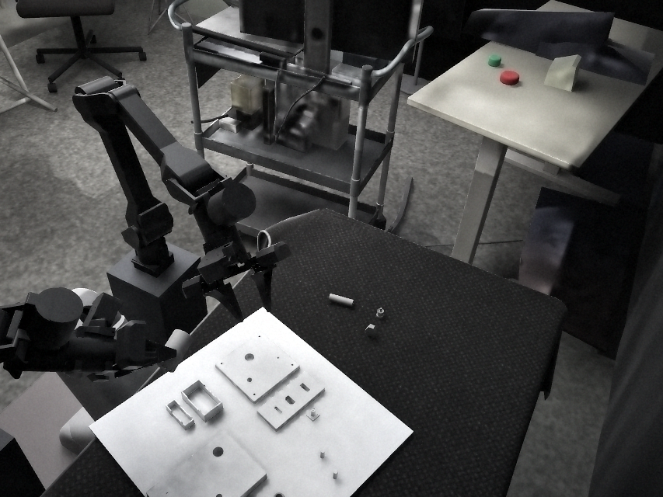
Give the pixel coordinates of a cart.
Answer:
(277, 194)

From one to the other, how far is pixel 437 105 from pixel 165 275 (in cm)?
108.0

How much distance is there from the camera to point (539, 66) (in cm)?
214.9

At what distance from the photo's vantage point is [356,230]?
4.543 ft

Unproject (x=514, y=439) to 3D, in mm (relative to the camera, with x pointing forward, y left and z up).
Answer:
(1012, -309, -323)

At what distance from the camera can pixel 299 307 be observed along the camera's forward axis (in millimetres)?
1203

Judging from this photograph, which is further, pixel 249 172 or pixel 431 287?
pixel 249 172

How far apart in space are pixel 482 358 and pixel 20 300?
1.79 m

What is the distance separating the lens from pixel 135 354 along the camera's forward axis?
779mm

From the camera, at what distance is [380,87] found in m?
1.86

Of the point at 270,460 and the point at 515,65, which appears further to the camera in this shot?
the point at 515,65

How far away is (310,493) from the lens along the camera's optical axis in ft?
3.01

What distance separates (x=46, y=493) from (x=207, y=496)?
250mm

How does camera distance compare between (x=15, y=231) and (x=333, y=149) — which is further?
(x=15, y=231)

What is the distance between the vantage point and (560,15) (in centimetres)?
218.8

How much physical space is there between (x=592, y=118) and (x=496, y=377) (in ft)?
3.76

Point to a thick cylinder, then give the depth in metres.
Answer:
(177,343), 0.898 metres

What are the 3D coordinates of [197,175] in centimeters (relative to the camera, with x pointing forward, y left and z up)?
(95.5, 21.6, 11.9)

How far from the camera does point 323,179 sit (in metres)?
2.05
